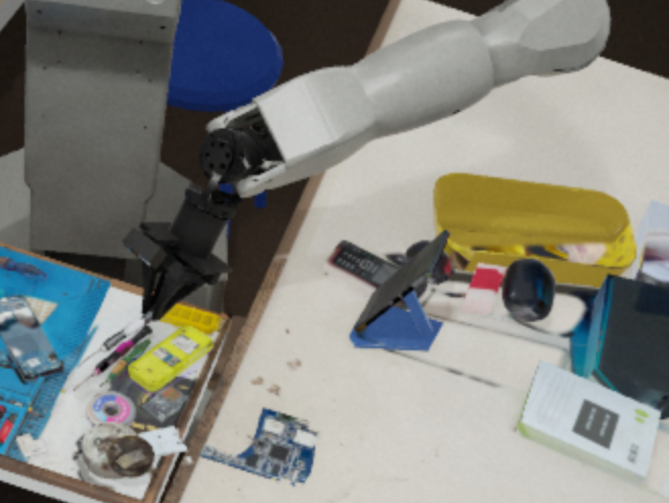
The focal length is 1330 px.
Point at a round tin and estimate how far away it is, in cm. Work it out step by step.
Position in the image: (96, 434)
Opposite edges: (97, 476), (115, 421)
Size in the image = sqrt((115 - 97)**2 + (476 - 421)**2) = 58 px
Actual size ~ 6.9 cm
Distance = focal length * actual size / size in the image = 1330 * 6.9 / 58 = 158.2 cm
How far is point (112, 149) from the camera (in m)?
1.824
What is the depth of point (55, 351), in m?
1.610
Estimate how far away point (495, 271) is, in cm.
179.3
